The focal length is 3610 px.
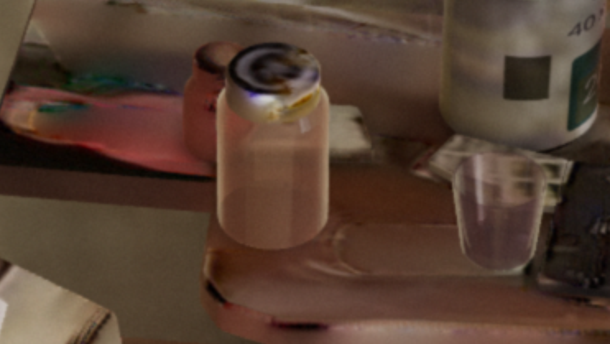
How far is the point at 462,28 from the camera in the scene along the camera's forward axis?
281.0 centimetres

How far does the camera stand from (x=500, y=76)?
2.812 meters

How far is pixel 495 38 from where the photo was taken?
9.161 feet

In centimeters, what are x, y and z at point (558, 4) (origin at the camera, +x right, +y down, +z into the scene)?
(19.5, -12.9, 278.1)

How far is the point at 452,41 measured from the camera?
9.288ft

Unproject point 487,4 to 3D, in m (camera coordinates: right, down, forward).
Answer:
(0.141, -0.129, 2.786)

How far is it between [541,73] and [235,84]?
10.39 inches

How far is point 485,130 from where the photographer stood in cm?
285.0

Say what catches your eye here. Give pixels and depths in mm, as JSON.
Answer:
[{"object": "white tub", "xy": [549, 102], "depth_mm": 2828}, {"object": "bottle", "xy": [293, 155], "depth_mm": 2705}]

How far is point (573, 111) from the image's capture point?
9.337 feet

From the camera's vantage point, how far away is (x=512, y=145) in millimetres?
2851

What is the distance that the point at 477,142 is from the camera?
285.5 cm
